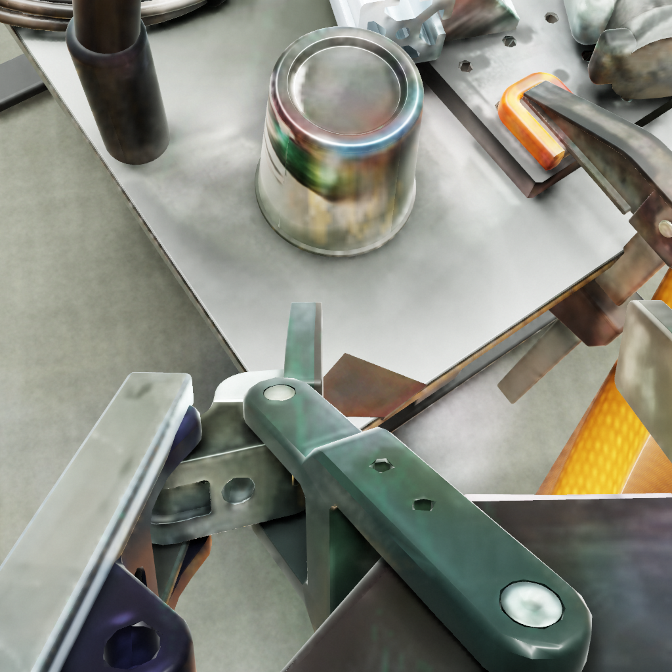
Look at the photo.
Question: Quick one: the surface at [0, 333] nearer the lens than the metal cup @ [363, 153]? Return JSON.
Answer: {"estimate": false}

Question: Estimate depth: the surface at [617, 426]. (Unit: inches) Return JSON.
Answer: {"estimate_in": 14.7}

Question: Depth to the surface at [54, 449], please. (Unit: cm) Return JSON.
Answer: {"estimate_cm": 103.1}

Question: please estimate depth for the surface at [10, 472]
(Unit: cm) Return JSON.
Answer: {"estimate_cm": 101.6}

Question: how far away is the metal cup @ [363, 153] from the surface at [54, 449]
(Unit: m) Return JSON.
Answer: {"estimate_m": 0.908}

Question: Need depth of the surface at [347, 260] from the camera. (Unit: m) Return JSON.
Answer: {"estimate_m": 0.302}

